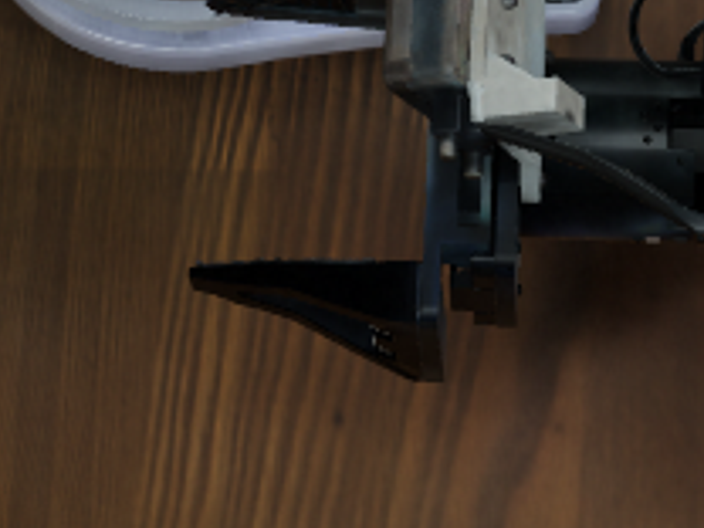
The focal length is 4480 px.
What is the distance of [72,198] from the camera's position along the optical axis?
1.61 metres

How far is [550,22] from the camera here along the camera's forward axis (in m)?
1.65

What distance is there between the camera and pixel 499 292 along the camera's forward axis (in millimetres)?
1377

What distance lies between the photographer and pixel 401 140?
1637 millimetres

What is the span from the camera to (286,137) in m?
1.63

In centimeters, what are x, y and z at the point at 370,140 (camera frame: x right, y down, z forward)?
(0.7, -4.5, 163.6)

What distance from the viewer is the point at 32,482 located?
5.096 ft

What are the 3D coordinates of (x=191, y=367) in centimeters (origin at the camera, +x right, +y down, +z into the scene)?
(-5.7, 3.6, 158.1)

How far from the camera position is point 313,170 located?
1.63 meters

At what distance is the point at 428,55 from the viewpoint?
4.300 ft

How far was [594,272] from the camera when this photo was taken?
161.3cm
